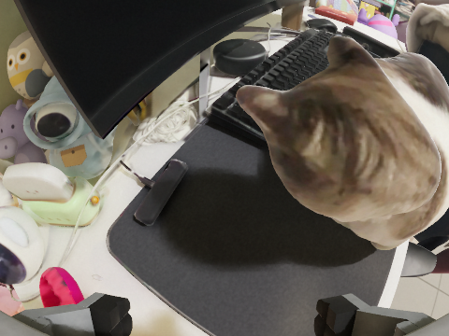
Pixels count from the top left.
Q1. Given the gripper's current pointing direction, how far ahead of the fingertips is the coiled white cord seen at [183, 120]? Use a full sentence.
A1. The forward distance from the fingertips along the approach axis to the coiled white cord is 0.211 meters.

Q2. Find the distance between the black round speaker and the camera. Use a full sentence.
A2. The black round speaker lies at roughly 0.343 meters from the camera.

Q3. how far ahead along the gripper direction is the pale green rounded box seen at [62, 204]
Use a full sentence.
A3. The remaining forward travel before the fingers are even with the pale green rounded box seen at [62, 204] is 0.125 meters.

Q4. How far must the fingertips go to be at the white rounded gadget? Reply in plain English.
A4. Straight-line range from the fingertips to the white rounded gadget: 0.237 meters.

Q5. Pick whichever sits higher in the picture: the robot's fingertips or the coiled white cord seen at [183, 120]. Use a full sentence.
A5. In the picture, the coiled white cord seen at [183, 120] appears higher than the robot's fingertips.

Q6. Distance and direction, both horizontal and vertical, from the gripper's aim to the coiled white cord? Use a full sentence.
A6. Aiming the tool tip at the coiled white cord without moving forward requires 0.058 meters to the left and 0.159 meters up.

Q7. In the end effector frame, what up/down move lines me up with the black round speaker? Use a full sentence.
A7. In the wrist view, the vertical jog that puts the tool tip in line with the black round speaker is 0.294 meters up.

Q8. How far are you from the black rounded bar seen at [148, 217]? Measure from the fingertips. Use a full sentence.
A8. The distance from the fingertips to the black rounded bar seen at [148, 217] is 0.177 meters.

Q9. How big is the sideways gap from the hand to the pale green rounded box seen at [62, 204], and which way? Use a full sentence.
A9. Measured sideways from the fingers, the position of the pale green rounded box seen at [62, 204] is 0.185 meters to the left.

